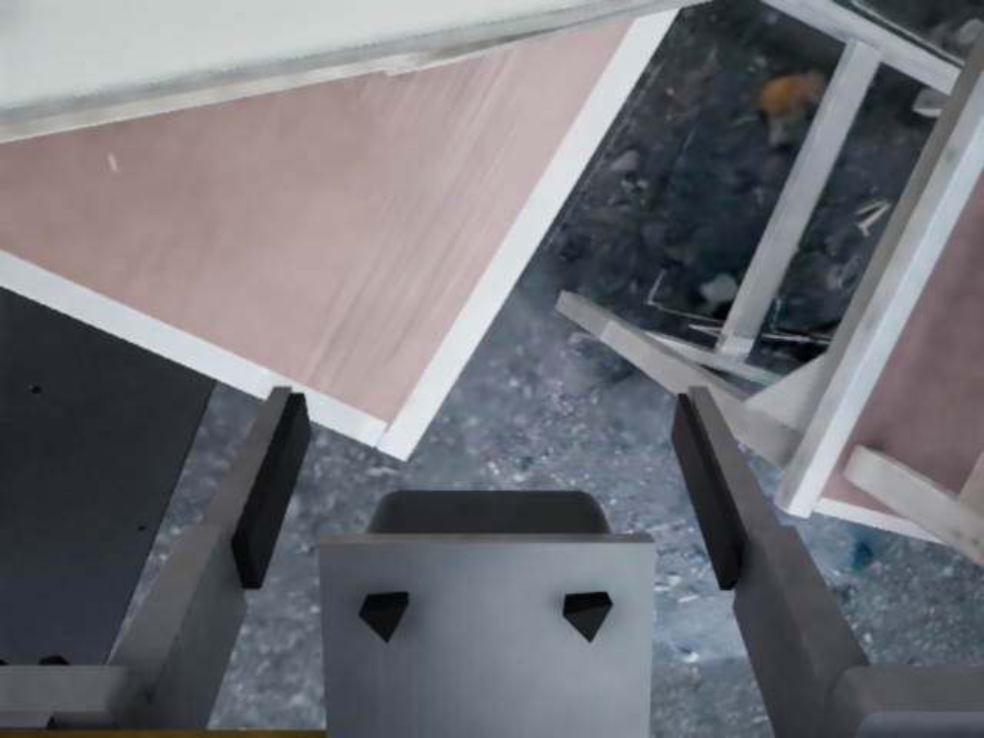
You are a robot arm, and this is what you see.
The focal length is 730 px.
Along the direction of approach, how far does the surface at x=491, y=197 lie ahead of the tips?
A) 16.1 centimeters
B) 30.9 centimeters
B) 30.9 centimeters

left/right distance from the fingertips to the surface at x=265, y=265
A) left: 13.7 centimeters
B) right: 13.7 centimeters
A) left: 13.7 centimeters

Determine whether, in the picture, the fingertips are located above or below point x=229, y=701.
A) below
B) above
B) above

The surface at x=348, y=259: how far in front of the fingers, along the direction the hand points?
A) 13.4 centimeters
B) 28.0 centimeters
B) 28.0 centimeters

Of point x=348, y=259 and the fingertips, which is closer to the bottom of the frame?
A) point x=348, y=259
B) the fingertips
B) the fingertips

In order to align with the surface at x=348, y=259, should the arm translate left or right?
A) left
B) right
A) left

